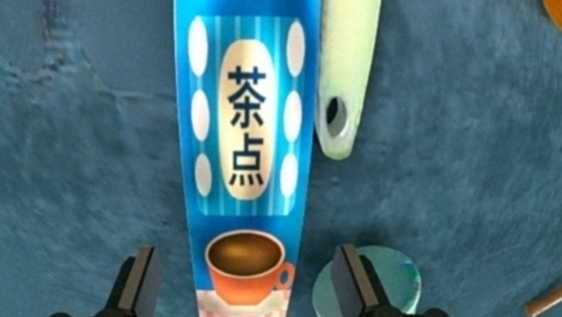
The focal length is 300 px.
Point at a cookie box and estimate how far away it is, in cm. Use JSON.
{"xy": [250, 46], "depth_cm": 10.1}
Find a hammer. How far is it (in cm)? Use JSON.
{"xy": [530, 305], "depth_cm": 26.2}
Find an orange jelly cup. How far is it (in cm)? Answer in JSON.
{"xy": [554, 8], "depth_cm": 10.9}
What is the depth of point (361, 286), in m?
0.097
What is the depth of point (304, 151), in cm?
11.5
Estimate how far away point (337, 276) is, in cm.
11.9
